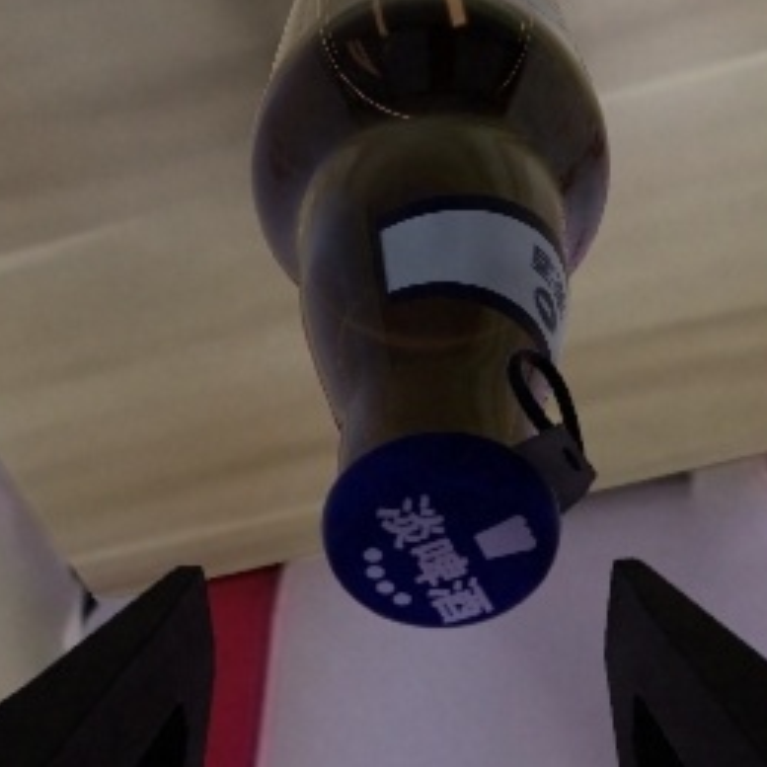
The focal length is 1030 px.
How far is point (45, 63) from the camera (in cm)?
30.5
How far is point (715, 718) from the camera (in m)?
0.077
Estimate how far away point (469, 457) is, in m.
0.113
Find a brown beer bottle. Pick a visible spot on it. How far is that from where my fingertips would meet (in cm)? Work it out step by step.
Where the fingertips would meet: pixel (409, 606), depth ~ 11.5 cm
Brown beer bottle: pixel (442, 60), depth ~ 17.5 cm
Forward = object depth - fingertip depth = 17.5 - 11.5 = 6.0 cm
Right of the fingertips ~ 0.4 cm
Down from the fingertips ~ -8.0 cm
Straight-line distance = sqrt(forward**2 + right**2 + down**2) = sqrt(6.0**2 + 0.4**2 + (-8.0)**2) = 10.0 cm
